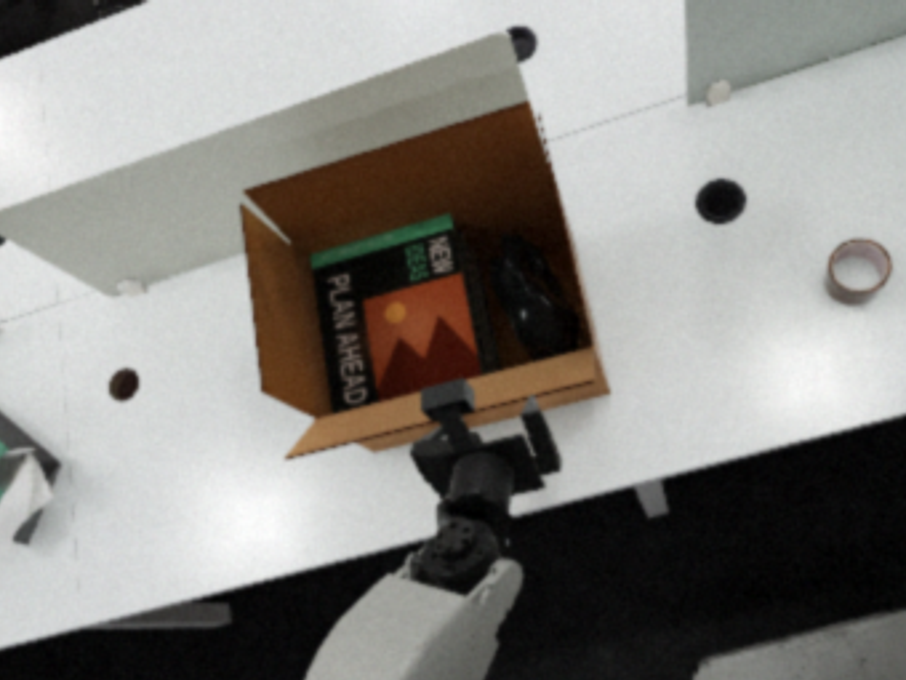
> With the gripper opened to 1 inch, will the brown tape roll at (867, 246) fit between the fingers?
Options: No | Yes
No
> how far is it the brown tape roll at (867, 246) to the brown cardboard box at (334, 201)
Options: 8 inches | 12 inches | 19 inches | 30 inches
30 inches
